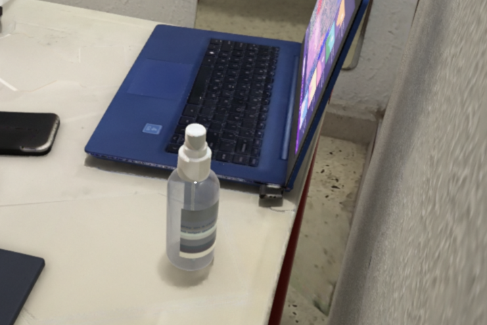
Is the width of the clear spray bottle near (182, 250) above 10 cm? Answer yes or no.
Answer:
no
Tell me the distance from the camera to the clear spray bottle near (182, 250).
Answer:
52.3 cm
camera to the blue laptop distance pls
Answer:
69.5 cm
